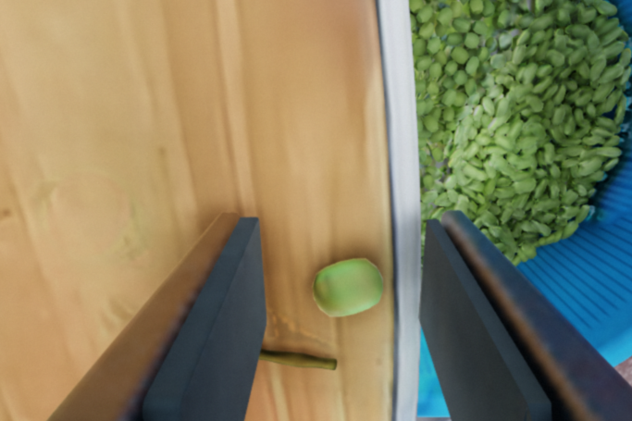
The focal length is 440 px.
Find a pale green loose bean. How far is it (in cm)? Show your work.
Location: (362, 288)
Edge pixels: (313, 296), (382, 279)
Span in the image = √((382 − 313)² + (296 − 279)²) = 71 px
Physical span ≈ 1.3 cm
Distance from the camera = focal length × physical span ÷ span in the image = 440 × 1.3 ÷ 71 = 8.1 cm
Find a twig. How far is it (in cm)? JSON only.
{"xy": [299, 360], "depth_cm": 9.1}
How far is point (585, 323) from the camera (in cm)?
32.4
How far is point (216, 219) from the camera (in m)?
0.07
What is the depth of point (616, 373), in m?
0.04
